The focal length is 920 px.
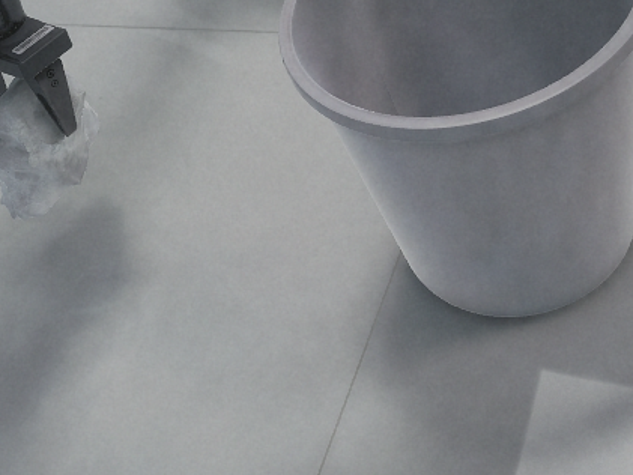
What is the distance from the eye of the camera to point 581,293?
65.1 centimetres

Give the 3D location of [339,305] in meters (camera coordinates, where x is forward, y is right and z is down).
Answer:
(0.723, 0.018, 0.053)

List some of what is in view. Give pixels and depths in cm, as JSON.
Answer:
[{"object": "grey trash bin", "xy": [394, 44], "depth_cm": 67.6}]

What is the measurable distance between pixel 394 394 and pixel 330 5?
0.278 m

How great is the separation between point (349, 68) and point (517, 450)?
0.286 m

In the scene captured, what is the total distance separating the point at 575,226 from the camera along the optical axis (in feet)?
1.905

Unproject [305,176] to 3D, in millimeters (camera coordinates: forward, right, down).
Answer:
(814, -9, -54)

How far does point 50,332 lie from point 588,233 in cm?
46.2

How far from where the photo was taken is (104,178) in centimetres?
89.6

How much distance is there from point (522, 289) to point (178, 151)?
395 millimetres

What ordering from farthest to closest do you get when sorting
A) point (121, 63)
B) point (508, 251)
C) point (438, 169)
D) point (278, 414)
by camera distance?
point (121, 63), point (278, 414), point (508, 251), point (438, 169)

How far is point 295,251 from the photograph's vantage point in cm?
76.8

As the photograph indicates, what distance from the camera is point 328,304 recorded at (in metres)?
0.727

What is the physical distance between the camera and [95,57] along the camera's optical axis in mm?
1018

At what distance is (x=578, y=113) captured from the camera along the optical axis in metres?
0.497

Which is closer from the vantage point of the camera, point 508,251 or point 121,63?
point 508,251

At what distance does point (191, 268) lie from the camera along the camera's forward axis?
31.24 inches

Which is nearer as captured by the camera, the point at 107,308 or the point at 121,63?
the point at 107,308
